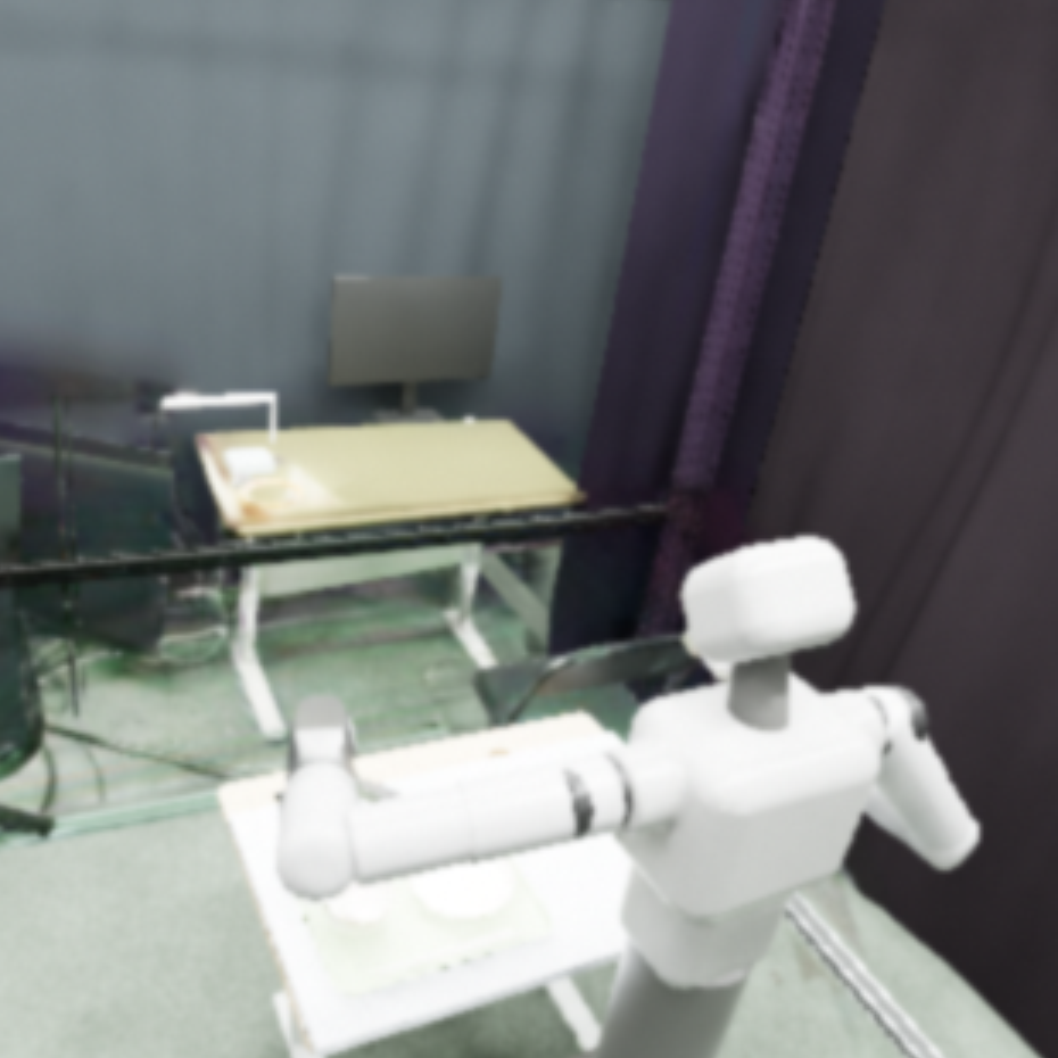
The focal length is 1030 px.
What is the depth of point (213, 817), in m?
2.685
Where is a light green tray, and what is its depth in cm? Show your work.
Pixel: (520, 912)
Opposite edges: (314, 947), (545, 907)
Size in the image = √((545 - 314)² + (947 - 907)²) = 234 px
Actual size ≈ 38.0 cm
Depth = focal length · actual size / size in the image = 1030 · 38.0 / 234 = 167.3 cm
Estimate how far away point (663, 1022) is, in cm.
136.7
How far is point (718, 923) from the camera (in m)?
1.246
